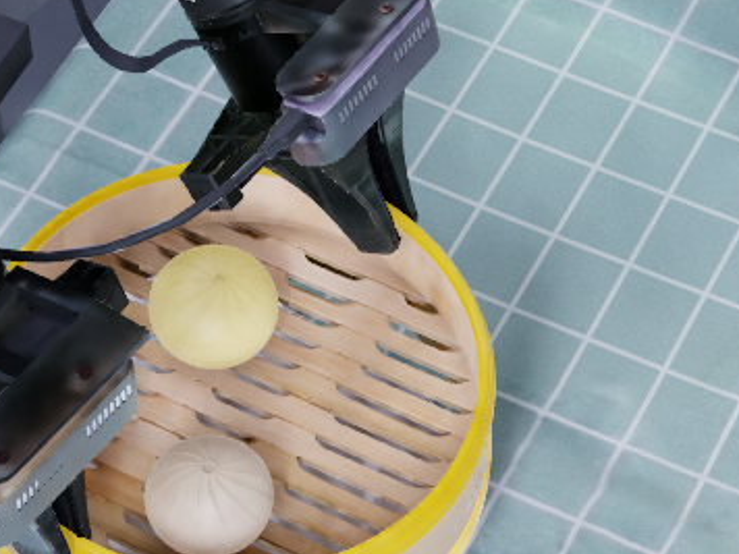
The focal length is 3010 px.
Looking through the camera, pixel (260, 509) is about one hundred twenty-two centimetres away.
The image puts the yellow bun seen at (208, 283) at a depth of one hundred twenty-seven centimetres.
A string stretched from pixel (135, 187) to the yellow bun seen at (208, 283) would measure six centimetres.
